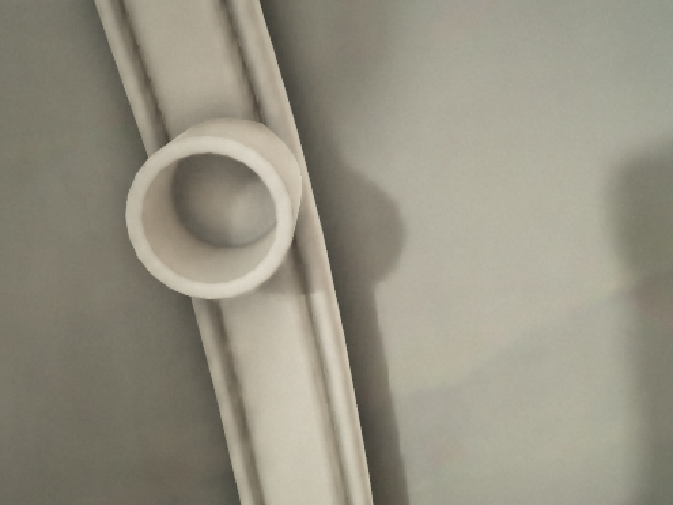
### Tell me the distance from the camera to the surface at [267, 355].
3 inches

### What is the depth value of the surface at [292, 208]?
3 inches

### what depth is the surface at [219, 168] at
3 inches

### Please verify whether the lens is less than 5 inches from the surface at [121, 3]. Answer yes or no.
yes

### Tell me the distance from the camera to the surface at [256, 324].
3 inches

